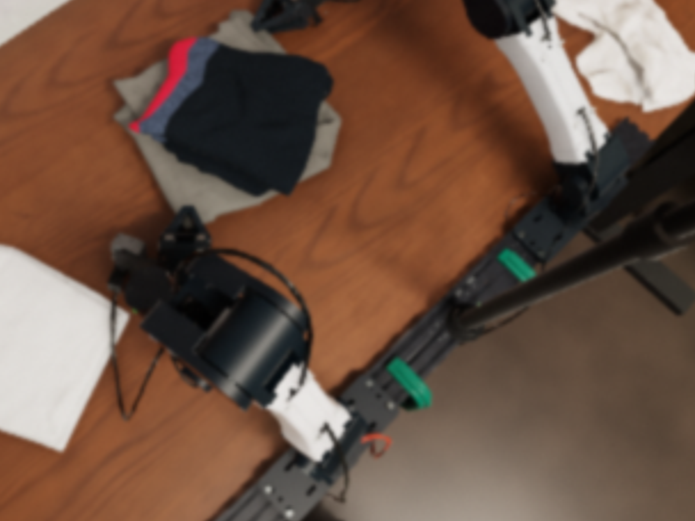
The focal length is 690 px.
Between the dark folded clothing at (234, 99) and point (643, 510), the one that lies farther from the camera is point (643, 510).
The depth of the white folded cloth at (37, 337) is 0.896 m.
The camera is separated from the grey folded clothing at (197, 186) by 0.954 m.
